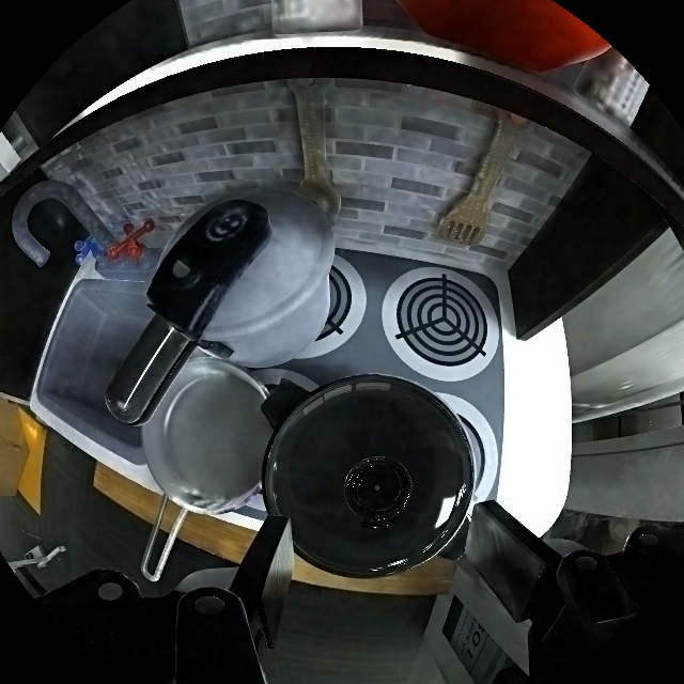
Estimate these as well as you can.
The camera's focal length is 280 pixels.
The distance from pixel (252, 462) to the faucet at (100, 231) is 28 cm.
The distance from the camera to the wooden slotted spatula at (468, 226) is 21 cm.
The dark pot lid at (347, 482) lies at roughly 11 cm from the camera.
